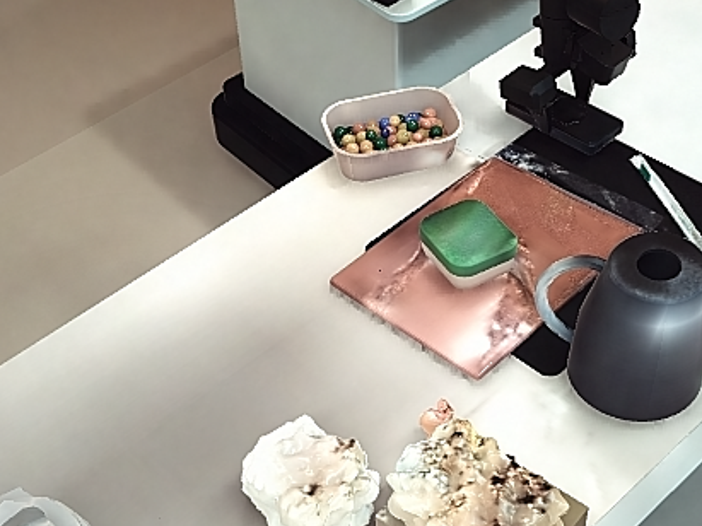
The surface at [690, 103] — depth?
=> 1485 millimetres
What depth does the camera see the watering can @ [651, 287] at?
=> 1022 millimetres
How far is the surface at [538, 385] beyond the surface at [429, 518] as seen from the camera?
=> 200 millimetres
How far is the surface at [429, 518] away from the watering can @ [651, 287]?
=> 293 millimetres
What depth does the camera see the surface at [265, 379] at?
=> 1187 millimetres
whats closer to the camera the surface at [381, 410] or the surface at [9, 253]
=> The surface at [381, 410]
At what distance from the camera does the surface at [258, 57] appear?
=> 2410 millimetres
